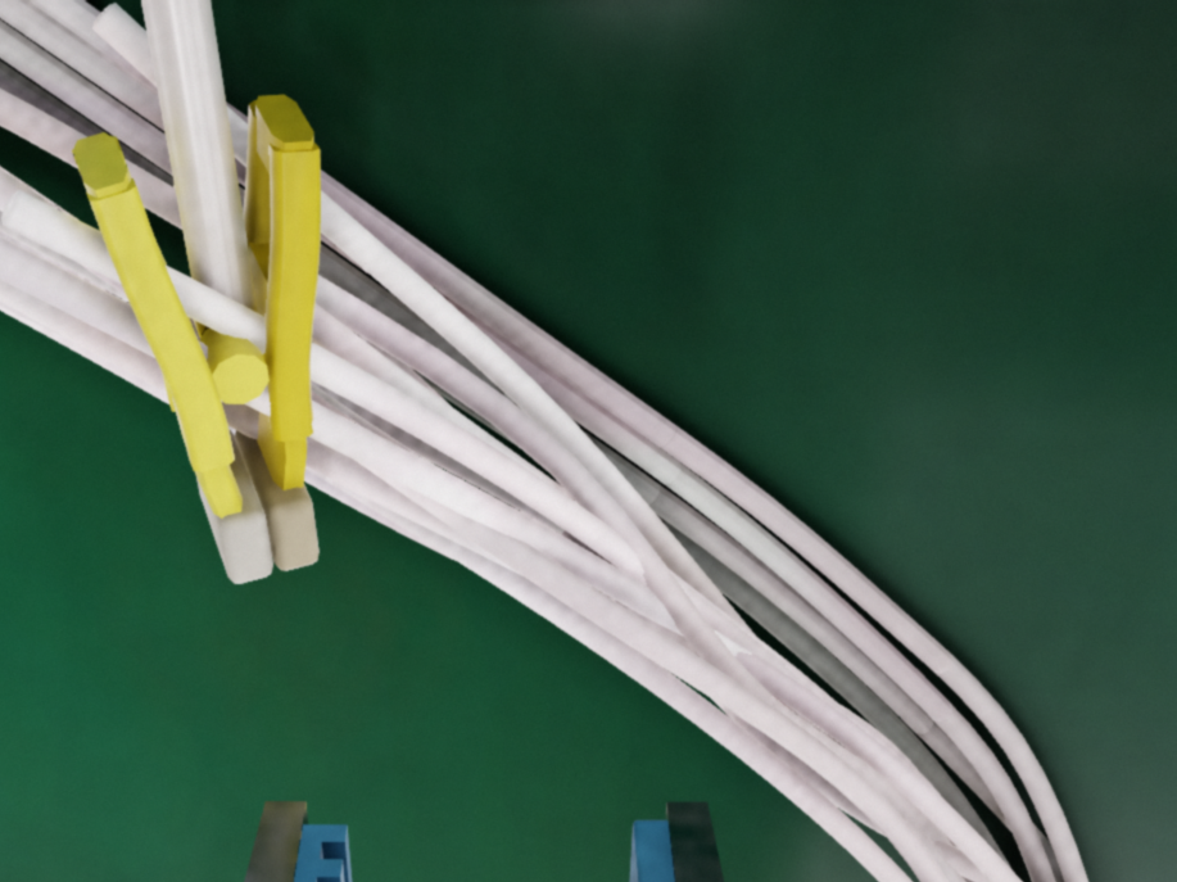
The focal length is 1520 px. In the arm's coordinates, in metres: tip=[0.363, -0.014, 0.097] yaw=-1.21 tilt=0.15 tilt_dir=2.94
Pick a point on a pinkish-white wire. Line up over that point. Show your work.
Pinkish-white wire: at (914, 682)
Where the gripper would land: (546, 357)
Offset right in the image ~ 0.057 m
Offset up in the image ~ -0.056 m
Image right, in the arm's axes = (cos(yaw), sin(yaw)) = (cos(-1.21), sin(-1.21)) = (0.353, -0.936)
Image up, in the arm's axes = (-sin(yaw), cos(yaw)) = (0.936, 0.353)
Move = offset right * image right + offset up * image up = 0.057 * (0.353, -0.936) + (-0.056) * (0.936, 0.353) = (-0.032, -0.073) m
Goal = tip + move = (0.363, -0.014) + (-0.032, -0.073) = (0.331, -0.087) m
Length of the move = sqrt((-0.032)**2 + (-0.073)**2) = 0.080 m
Lined up before moving (within 0.02 m)? 0.080 >= 0.02, so no
